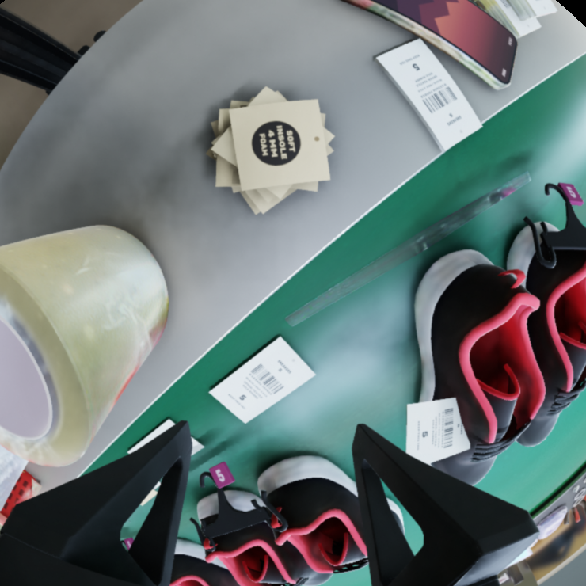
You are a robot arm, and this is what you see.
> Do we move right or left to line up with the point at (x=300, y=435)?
From what I can see, right.
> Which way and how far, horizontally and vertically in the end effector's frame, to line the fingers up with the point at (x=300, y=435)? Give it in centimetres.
The in-plane displacement from the gripper axis to the point at (x=300, y=435) amounts to 2.4 centimetres to the right and 11.7 centimetres down.
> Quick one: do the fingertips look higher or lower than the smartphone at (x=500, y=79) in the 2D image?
In the 2D image, the fingertips appear lower than the smartphone at (x=500, y=79).
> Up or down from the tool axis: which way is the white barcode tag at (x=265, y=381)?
To aim directly at the white barcode tag at (x=265, y=381), the end effector must shift, in its own frame, down.
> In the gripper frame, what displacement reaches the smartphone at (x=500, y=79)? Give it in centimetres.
The gripper should go 16.8 centimetres to the right, 20.8 centimetres up and 9.7 centimetres forward.
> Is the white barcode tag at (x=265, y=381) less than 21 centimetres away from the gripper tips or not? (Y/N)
Y
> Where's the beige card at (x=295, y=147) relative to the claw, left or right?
Right for the beige card at (x=295, y=147).
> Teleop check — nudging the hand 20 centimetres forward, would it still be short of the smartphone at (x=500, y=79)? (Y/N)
N
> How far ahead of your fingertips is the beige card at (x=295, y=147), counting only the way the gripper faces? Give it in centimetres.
Roughly 7.8 centimetres.
